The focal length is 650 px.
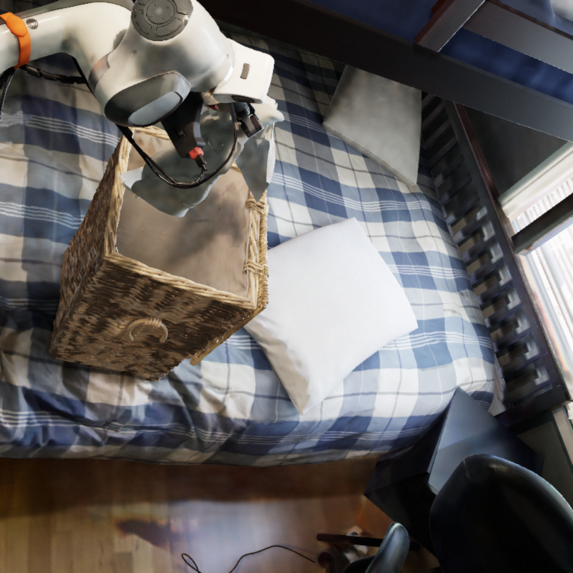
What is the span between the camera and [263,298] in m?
1.31

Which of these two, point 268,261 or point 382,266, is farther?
point 382,266

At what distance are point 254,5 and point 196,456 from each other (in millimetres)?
1210

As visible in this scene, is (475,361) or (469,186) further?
(469,186)

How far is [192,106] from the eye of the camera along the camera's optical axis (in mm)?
916

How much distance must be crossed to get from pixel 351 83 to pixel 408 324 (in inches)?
41.48

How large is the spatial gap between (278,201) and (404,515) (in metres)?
1.15

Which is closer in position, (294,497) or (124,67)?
(124,67)

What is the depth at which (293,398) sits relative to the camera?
183.6 cm

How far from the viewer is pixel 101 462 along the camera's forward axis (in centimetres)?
216.4

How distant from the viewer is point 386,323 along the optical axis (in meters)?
2.00

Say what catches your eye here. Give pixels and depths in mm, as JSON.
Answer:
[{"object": "grey pillow", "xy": [366, 101], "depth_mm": 2566}, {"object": "white pillow", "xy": [322, 269], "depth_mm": 1986}]

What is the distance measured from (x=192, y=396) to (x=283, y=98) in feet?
4.24

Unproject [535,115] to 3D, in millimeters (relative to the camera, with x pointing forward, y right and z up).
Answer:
(1800, 687, 473)

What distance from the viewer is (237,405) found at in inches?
70.21

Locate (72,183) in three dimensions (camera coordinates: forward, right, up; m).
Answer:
(1.822, -0.598, 0.289)

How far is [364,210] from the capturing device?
8.050ft

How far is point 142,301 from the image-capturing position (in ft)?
4.25
